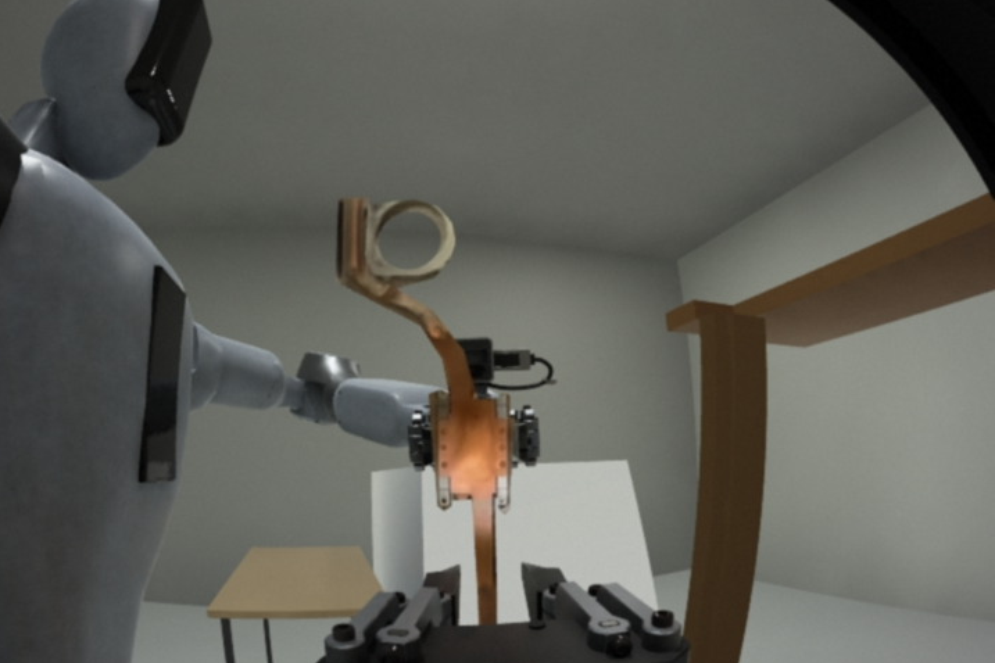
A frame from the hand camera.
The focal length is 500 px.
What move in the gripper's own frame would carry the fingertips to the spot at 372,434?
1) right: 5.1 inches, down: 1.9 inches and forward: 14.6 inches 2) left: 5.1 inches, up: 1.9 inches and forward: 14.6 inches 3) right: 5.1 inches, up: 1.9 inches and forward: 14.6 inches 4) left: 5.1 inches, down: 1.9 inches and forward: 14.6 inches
2) left: 5.1 inches, up: 1.9 inches and forward: 14.6 inches

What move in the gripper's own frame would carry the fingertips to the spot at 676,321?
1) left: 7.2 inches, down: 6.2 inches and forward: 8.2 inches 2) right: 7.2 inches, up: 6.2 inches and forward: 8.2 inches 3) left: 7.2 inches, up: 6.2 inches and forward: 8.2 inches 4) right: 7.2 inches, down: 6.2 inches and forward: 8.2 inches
2) right: 7.2 inches, up: 6.2 inches and forward: 8.2 inches

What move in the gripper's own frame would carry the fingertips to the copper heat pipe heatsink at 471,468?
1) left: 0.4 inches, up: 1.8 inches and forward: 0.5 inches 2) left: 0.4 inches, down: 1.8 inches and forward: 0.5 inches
1) left: 0.4 inches, up: 1.8 inches and forward: 0.5 inches

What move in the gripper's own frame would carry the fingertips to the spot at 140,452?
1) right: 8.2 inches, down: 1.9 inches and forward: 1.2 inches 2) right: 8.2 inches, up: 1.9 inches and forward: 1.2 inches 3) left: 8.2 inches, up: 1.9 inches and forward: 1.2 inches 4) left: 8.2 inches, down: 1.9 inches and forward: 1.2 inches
3) left: 8.2 inches, up: 1.9 inches and forward: 1.2 inches

